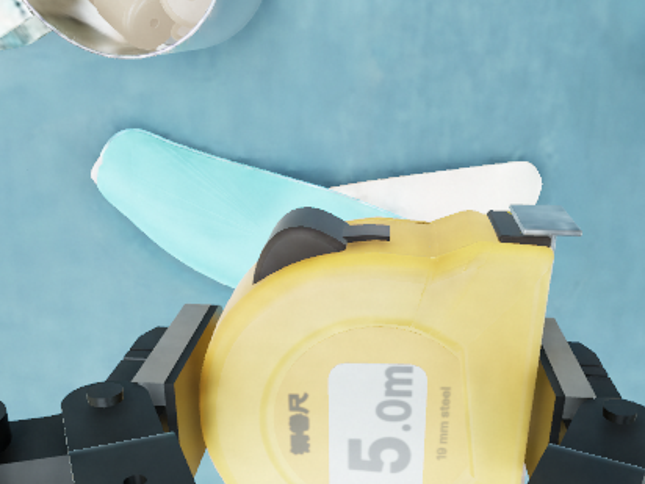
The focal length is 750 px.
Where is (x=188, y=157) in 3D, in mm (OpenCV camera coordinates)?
(-53, -32, 325)

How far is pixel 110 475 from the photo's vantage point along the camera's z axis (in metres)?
0.084

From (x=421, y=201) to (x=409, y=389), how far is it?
199 mm

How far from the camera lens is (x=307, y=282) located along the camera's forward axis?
12.3 cm

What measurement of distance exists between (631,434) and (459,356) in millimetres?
33

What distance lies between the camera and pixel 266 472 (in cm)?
13.3

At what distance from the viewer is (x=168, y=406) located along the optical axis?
0.119 meters

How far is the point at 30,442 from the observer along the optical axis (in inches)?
4.29

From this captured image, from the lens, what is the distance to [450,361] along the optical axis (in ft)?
0.408

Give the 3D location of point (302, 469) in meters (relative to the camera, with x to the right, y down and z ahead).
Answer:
(-0.003, 0.041, 0.133)

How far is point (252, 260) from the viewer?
0.317m

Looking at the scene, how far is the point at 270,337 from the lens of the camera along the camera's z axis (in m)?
0.126

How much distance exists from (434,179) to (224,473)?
20.4cm

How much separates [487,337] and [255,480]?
5.0 centimetres
